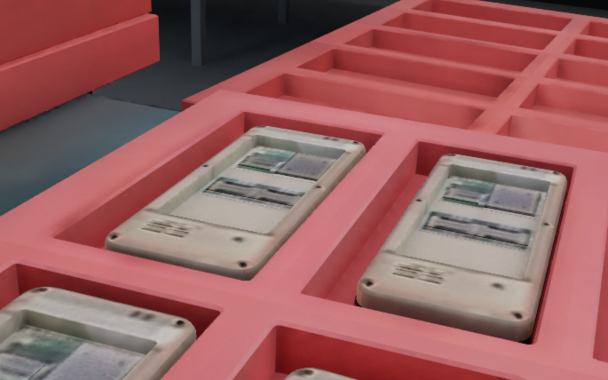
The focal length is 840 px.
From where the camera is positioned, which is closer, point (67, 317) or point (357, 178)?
point (67, 317)

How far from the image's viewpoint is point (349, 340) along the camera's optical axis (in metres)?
0.20

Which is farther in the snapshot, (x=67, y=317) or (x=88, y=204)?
(x=88, y=204)

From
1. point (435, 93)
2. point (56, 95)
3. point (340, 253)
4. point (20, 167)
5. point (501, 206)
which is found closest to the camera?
point (340, 253)

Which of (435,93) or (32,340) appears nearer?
(32,340)

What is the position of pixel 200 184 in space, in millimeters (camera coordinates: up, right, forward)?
(2, -35, 288)

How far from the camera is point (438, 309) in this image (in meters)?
0.22

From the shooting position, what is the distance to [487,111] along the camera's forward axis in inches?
18.61

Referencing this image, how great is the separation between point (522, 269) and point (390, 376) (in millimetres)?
67

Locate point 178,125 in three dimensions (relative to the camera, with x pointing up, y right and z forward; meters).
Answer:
(0.025, -0.048, 0.331)

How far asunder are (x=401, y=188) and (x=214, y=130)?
0.08 m

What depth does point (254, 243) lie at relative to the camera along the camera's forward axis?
9.56 inches

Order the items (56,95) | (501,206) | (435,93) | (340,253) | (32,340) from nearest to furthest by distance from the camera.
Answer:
(32,340)
(340,253)
(501,206)
(56,95)
(435,93)

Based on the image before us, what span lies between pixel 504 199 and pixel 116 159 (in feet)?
0.45

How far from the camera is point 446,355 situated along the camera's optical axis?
7.63 inches

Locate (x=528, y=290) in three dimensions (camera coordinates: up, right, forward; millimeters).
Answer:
(-27, 61, 223)

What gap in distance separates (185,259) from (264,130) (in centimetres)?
10.8

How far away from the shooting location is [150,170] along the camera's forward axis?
29.0 centimetres

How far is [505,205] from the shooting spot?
0.935ft

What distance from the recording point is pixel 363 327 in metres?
0.20

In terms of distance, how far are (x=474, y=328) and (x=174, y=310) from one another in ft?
0.25

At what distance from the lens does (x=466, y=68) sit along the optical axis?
0.56 m

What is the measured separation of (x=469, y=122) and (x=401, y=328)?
0.30 metres
